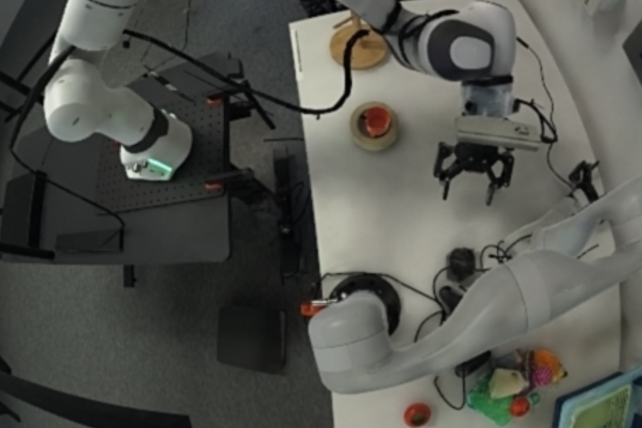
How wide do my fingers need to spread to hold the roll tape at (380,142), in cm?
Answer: 11.3
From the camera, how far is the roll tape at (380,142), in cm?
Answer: 67.0
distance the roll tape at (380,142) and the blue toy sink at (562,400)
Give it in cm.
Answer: 77.5
